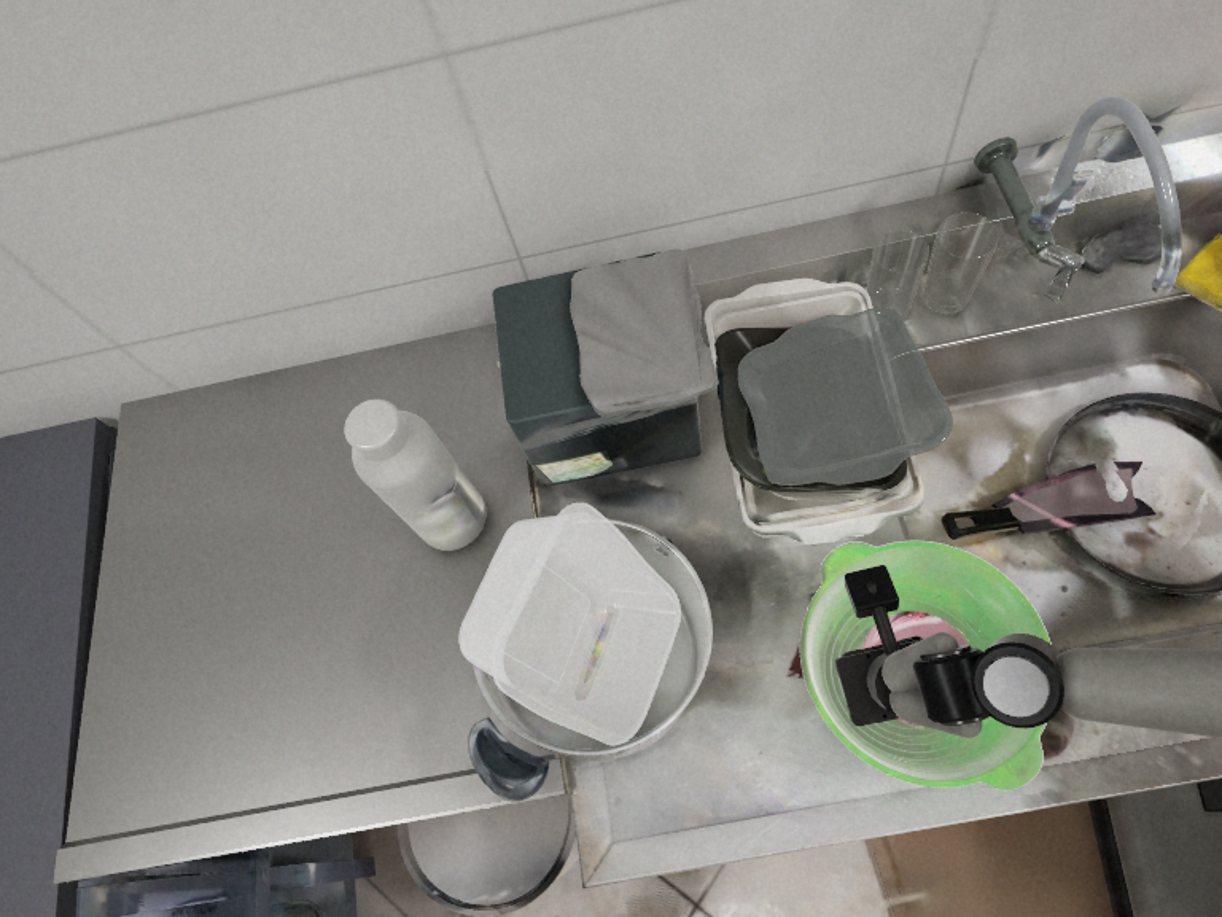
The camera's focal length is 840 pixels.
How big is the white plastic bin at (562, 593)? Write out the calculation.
Physical size ≈ 20.7 cm
Edge pixels: (532, 711), (621, 533)
Size in pixels = √((621 - 532)² + (711 - 533)²) = 199 px
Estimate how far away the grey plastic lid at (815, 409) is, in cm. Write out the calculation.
Physical size ≈ 21.3 cm
Edge pixels: (755, 431), (928, 369)
Size in pixels = √((928 - 755)² + (431 - 369)²) = 184 px
Depth = focal length · physical size / size in pixels = 840 · 21.3 / 184 = 97.2 cm
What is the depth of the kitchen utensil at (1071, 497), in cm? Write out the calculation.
Physical size ≈ 7.8 cm
Edge pixels: (1068, 471), (1076, 526)
Size in pixels = √((1076 - 1068)² + (526 - 471)²) = 56 px
Depth = focal length · physical size / size in pixels = 840 · 7.8 / 56 = 117.0 cm
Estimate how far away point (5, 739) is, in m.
1.084
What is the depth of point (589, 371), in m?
0.957
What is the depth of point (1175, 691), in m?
0.579
